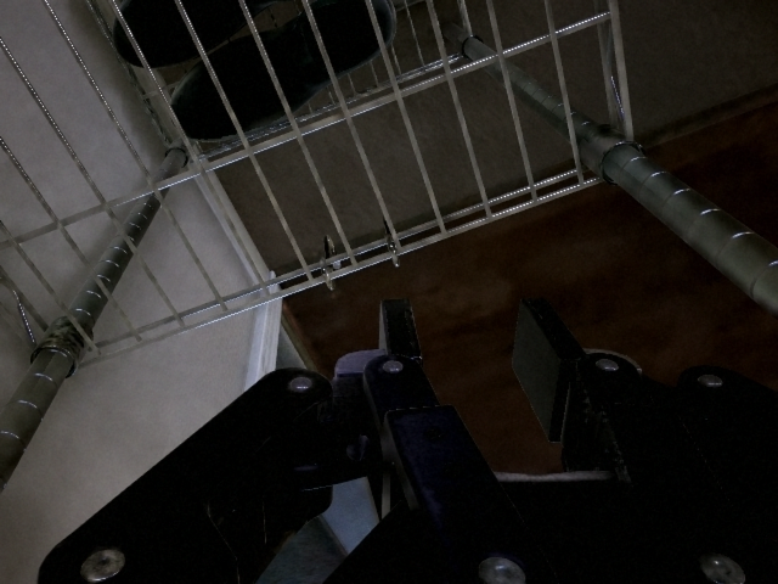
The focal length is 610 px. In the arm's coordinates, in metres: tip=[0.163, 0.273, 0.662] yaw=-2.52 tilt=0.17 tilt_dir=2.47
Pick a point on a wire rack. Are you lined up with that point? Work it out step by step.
Wire rack: pixel (742, 259)
Spot straight below the gripper: (353, 32)
Error right in the image ≈ 0.134 m
Error up in the image ≈ -0.014 m
Image right, in the arm's axes = (cos(yaw), sin(yaw)) = (cos(-2.52), sin(-2.52)) = (-0.813, -0.582)
Image up, in the arm's axes = (-sin(yaw), cos(yaw)) = (0.582, -0.813)
Move = error right × image right + error up × image up = 0.134 × (-0.813, -0.582) + (-0.014) × (0.582, -0.813) = (-0.117, -0.067) m
Target = tip + move = (0.163, 0.273) + (-0.117, -0.067) = (0.046, 0.206) m
Distance to move = √((-0.117)² + (-0.067)²) = 0.135 m
Lined up (within 0.02 m)? 0.135 ≥ 0.02, so no
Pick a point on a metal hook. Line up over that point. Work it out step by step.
Metal hook: pixel (326, 236)
Spot straight below the gripper: (353, 32)
Error right in the image ≈ -0.036 m
Error up in the image ≈ -0.093 m
Image right, in the arm's axes = (cos(yaw), sin(yaw)) = (cos(-2.52), sin(-2.52)) = (-0.813, -0.582)
Image up, in the arm's axes = (-sin(yaw), cos(yaw)) = (0.582, -0.813)
Move = error right × image right + error up × image up = -0.036 × (-0.813, -0.582) + (-0.093) × (0.582, -0.813) = (-0.025, 0.097) m
Target = tip + move = (0.163, 0.273) + (-0.025, 0.097) = (0.138, 0.370) m
Distance to move = √((-0.025)² + 0.097²) = 0.100 m
Lined up to begin with (within 0.02 m)? 0.100 ≥ 0.02, so no
